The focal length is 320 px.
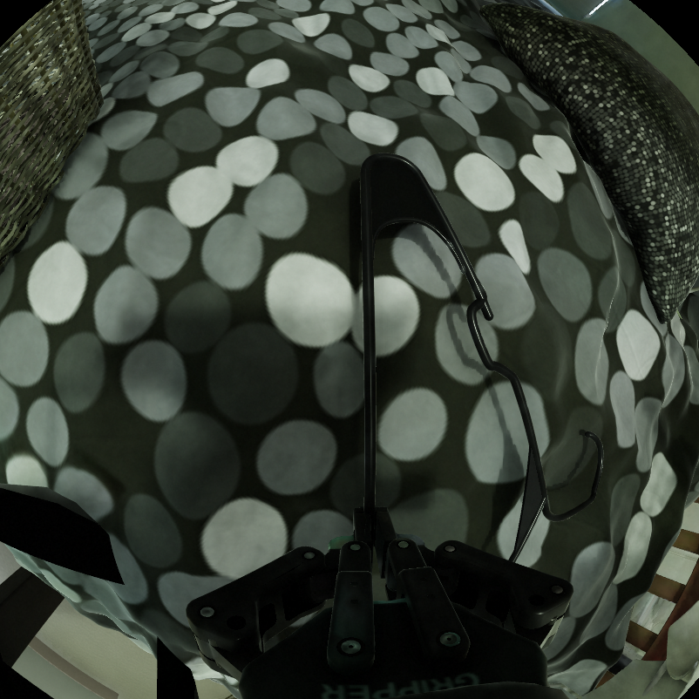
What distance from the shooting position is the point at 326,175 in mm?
179

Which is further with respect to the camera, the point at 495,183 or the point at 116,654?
the point at 116,654

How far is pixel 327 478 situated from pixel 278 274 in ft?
0.389

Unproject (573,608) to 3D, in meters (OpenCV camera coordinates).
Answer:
(0.231, 0.255, 0.195)

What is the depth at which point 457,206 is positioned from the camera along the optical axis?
228 mm

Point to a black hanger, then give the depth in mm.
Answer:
(393,189), 162 mm

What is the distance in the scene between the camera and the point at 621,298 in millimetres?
255

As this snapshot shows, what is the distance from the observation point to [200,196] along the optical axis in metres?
0.165

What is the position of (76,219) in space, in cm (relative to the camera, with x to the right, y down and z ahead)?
(-15.2, -7.7, 12.6)

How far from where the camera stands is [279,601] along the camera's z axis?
0.284 feet

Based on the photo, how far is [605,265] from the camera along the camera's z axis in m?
0.239

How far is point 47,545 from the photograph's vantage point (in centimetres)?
1.0

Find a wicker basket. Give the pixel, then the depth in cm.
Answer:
[22, 187], 8.8 cm

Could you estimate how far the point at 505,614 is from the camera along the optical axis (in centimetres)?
8.2

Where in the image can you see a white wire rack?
[696,288]

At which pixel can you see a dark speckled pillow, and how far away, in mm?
(634, 181), 224 mm

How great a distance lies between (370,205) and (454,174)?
0.421ft

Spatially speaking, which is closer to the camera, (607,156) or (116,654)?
(607,156)

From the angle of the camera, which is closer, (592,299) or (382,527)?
(382,527)

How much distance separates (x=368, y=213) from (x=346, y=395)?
99mm

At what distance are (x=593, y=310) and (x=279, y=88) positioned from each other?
318 millimetres
